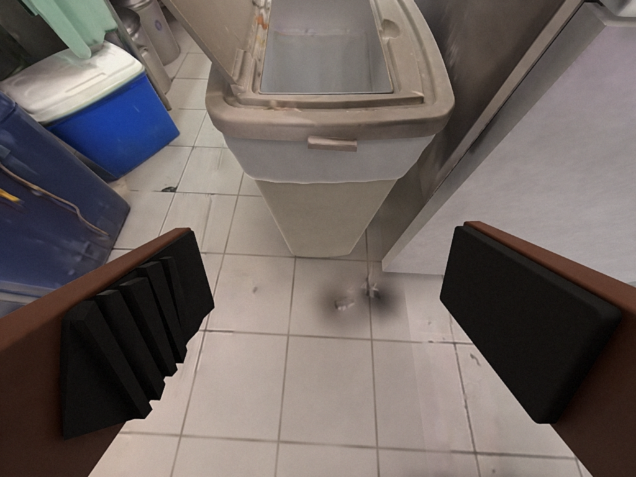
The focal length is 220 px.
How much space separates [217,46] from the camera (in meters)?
0.312

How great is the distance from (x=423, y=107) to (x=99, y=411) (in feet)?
1.330

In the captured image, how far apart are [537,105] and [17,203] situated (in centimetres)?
112.3

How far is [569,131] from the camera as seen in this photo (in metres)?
0.280

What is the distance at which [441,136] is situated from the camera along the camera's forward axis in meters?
0.403

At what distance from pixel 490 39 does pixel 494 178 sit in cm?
18.7

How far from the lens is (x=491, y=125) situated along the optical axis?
0.317 meters

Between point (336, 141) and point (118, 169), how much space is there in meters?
1.273

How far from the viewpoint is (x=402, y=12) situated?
18.37 inches

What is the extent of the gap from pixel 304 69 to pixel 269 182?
40.9 cm

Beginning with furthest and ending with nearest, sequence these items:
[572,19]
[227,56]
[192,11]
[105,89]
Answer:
[105,89] > [227,56] > [192,11] > [572,19]

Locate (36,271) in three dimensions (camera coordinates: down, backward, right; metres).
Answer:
(0.100, -0.691, -0.865)

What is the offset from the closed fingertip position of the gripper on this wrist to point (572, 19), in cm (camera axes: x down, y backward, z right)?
(-22.0, -14.9, 24.3)

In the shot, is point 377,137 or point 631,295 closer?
point 631,295

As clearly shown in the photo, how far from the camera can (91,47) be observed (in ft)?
3.117

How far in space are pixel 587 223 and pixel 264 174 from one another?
0.666 m

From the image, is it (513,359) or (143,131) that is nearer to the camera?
(513,359)

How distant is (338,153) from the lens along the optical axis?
0.365 meters

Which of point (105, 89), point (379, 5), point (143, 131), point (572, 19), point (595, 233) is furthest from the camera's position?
point (143, 131)

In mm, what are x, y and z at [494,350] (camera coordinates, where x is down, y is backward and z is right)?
(25, -49, 39)

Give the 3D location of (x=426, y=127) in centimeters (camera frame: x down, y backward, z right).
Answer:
(-16.0, -32.5, 15.7)

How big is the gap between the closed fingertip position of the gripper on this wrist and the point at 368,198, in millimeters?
483

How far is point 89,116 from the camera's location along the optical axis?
900mm

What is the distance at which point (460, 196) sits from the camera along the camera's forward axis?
408mm

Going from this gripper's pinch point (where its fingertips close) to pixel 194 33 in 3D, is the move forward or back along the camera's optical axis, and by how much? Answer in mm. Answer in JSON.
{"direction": "forward", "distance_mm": 200}

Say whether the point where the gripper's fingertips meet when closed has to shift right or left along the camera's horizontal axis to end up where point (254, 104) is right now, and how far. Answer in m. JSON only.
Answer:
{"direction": "left", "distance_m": 0.096}

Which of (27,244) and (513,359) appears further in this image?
(27,244)
